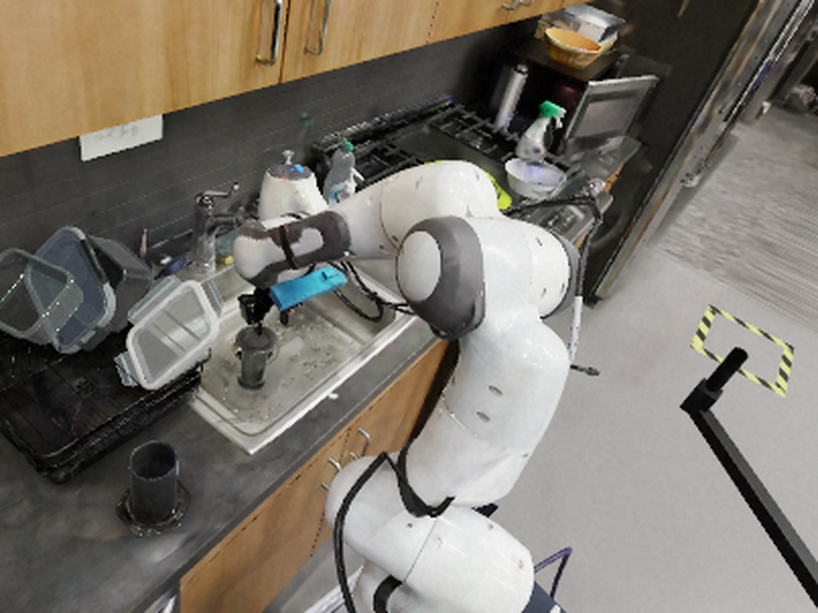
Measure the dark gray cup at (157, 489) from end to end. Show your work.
True size ≈ 14.1 cm
Edge pixels: (145, 535), (169, 444)
Size in the image = √((169 − 145)² + (535 − 444)²) = 94 px
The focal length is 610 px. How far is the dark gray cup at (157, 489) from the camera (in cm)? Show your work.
Distance = focal length × true size ÷ size in the image = 610 × 14.1 ÷ 94 = 91.5 cm
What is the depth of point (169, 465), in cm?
90.2
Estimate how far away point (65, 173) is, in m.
1.107
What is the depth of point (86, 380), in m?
1.054
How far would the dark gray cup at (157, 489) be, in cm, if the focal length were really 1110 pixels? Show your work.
Distance = focal length × true size ÷ size in the image = 1110 × 14.1 ÷ 94 = 166.5 cm
